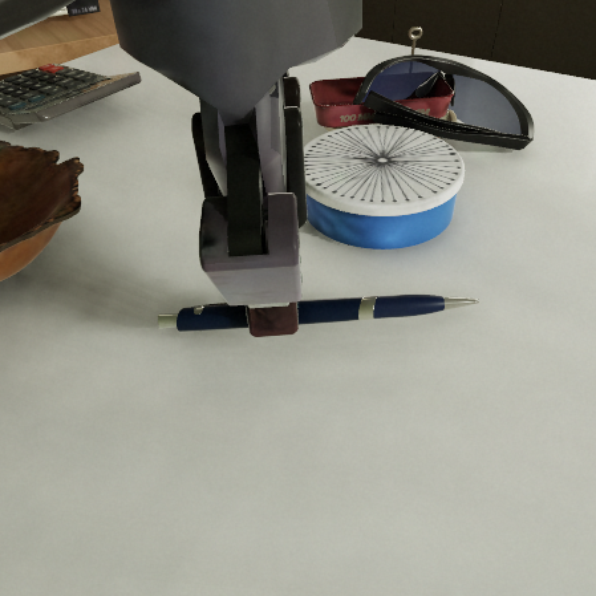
range to the dark blue pen at (x=365, y=309): 25 cm
more distant: the calculator at (x=65, y=82) or the blue tape roll at (x=369, y=227): the calculator
camera range to the black sunglasses at (x=481, y=93): 41 cm
farther object (the spot at (x=527, y=487) | the spot at (x=393, y=321)): the spot at (x=393, y=321)
the spot at (x=429, y=351) depth value: 27 cm
